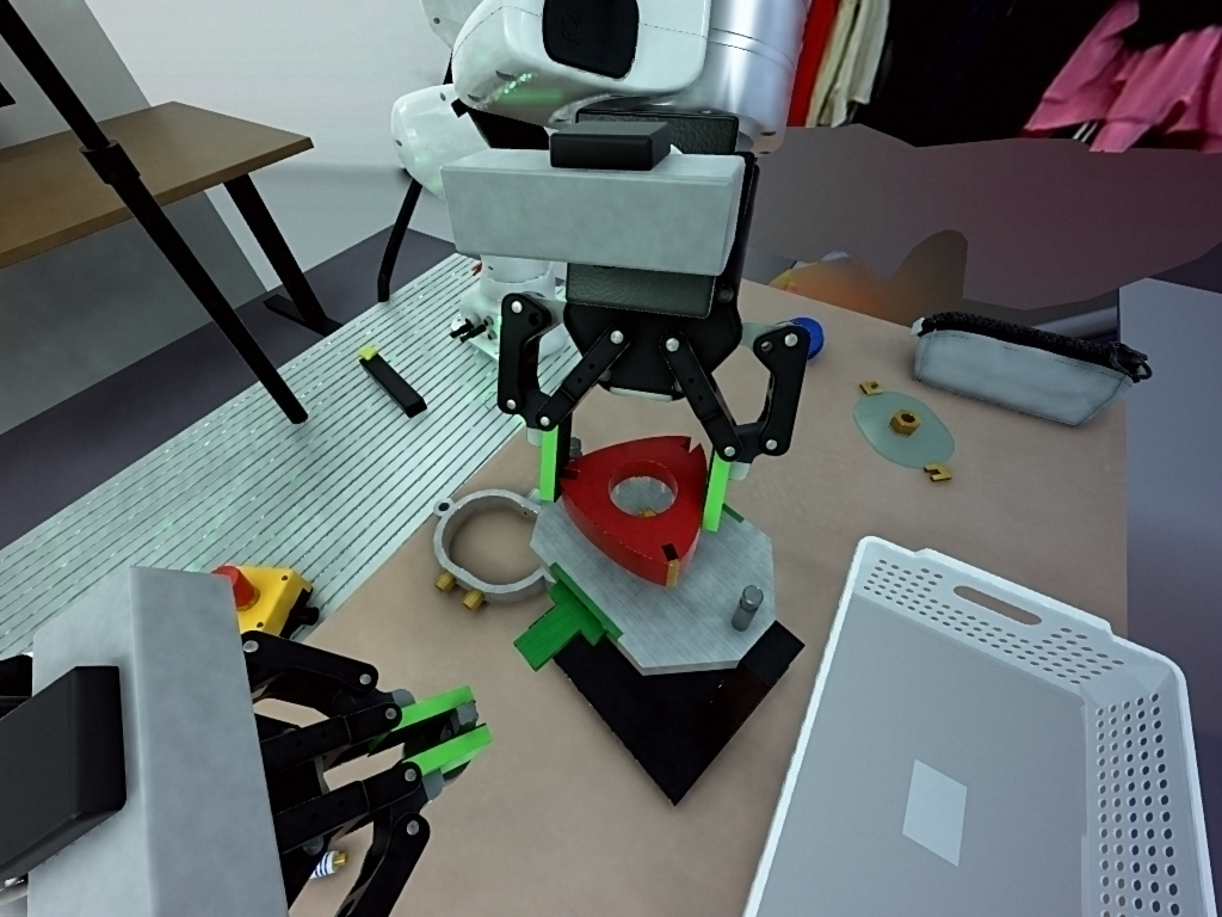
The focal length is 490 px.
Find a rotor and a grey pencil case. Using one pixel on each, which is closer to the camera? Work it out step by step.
Rotor: pixel (676, 533), depth ≈ 24.1 cm
Grey pencil case: pixel (976, 354), depth ≈ 58.8 cm
Depths: 24.1 < 58.8
Answer: rotor
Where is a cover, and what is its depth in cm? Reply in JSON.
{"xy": [912, 424], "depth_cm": 56.4}
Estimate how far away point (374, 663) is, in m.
0.429
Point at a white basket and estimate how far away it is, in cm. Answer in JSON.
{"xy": [932, 709], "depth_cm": 39.1}
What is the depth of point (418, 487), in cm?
70.3
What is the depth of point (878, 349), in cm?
68.1
